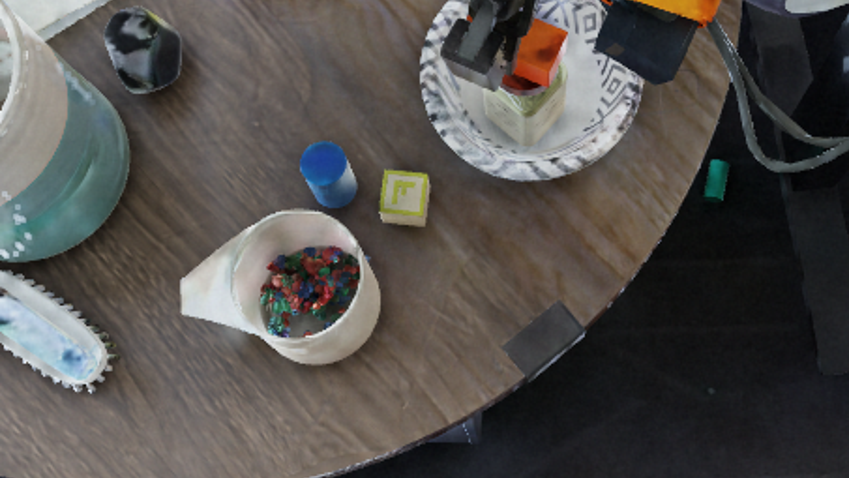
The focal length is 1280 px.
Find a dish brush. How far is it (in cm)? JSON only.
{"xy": [40, 332], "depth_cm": 76.1}
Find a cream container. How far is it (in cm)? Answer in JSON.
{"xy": [244, 265], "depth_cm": 77.1}
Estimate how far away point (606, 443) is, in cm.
182.5
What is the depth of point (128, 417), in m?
0.813
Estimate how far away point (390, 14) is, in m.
0.911
